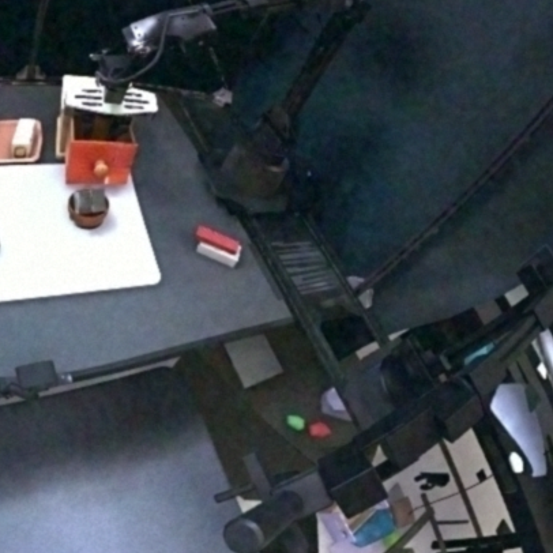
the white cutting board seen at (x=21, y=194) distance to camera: 40.2 centimetres.
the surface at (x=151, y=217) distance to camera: 53.4 centimetres.
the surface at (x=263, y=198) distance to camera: 67.9 centimetres.
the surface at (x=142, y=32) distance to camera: 30.2 centimetres.
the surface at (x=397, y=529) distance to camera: 116.1 centimetres.
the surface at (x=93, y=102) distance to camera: 38.1 centimetres.
